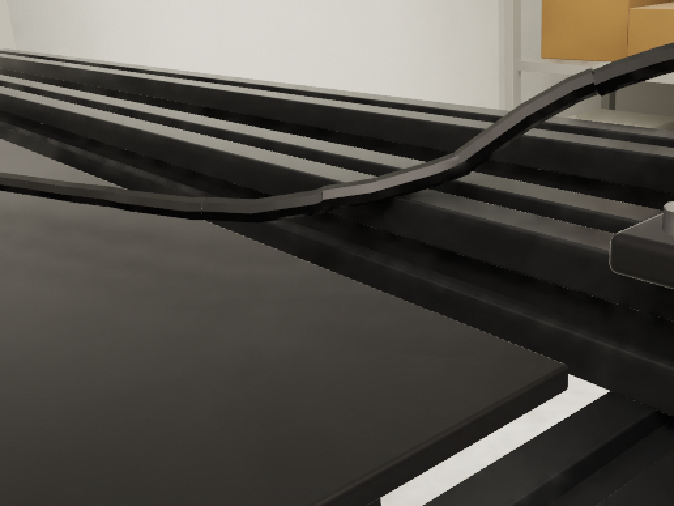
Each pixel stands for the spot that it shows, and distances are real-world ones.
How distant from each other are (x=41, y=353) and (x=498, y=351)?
0.339 feet

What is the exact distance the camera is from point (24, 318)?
0.208m

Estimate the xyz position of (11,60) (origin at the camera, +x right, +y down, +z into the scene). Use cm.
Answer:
(-26.1, -15.4, 64.7)

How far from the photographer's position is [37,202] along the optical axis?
315 mm

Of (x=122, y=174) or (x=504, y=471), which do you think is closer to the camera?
(x=504, y=471)

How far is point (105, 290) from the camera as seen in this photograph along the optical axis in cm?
22.2

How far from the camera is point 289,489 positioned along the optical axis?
134 mm

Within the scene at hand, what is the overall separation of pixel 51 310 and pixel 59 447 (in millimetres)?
69

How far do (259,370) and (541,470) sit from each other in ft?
0.200

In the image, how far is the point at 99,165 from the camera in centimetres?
35.6

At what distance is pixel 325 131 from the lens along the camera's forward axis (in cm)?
34.9

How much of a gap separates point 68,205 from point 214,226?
0.072m

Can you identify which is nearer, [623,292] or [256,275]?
[623,292]

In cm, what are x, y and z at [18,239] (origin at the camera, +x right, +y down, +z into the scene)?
(-10.6, -0.4, 27.1)

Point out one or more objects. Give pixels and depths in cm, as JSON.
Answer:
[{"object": "thin dark strip", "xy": [112, 199], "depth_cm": 23.5}]

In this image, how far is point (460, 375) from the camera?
165mm

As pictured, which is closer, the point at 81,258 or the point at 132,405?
the point at 132,405

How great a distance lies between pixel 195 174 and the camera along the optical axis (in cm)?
29.7
